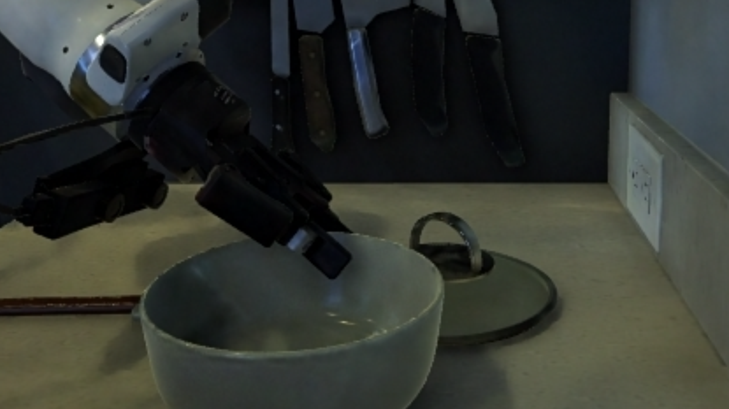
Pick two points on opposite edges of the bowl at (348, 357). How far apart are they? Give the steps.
Actual span ~ 15.7 cm
Opposite edges: (147, 355), (439, 330)
Span in the image = sqrt((439 - 147)**2 + (355 - 330)**2) = 293 px
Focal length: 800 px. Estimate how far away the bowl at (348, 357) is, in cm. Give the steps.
Distance = focal length * actual span / span in the image = 800 * 15.7 / 293 = 42.9 cm
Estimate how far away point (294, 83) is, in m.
0.92
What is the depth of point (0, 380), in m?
0.51
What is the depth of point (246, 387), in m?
0.40
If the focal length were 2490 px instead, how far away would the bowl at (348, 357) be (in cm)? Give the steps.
Distance = focal length * actual span / span in the image = 2490 * 15.7 / 293 = 133.4 cm
